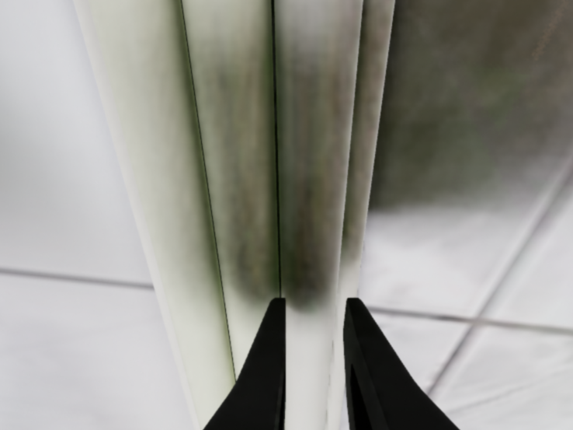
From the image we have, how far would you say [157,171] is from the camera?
3.80 inches

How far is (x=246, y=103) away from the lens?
8.7 cm

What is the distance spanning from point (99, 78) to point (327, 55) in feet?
0.158

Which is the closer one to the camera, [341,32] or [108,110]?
[341,32]

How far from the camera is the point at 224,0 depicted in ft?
0.247

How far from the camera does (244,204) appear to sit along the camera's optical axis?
10.2 centimetres

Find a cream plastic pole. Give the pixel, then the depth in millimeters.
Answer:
(170, 211), 103 millimeters

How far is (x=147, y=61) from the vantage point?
3.23 inches

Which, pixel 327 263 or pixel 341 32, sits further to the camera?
pixel 327 263

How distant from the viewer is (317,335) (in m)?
0.132

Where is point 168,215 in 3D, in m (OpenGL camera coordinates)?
(-0.025, 0.000, -0.104)

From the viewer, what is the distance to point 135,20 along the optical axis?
7.8 centimetres

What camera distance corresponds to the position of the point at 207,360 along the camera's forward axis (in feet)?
0.460

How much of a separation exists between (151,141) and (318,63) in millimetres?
35

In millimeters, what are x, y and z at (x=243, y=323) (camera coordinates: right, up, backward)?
(-11, -29, -129)

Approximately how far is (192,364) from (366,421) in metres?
0.058

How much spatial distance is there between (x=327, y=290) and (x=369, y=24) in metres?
0.063

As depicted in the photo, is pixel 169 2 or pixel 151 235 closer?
pixel 169 2
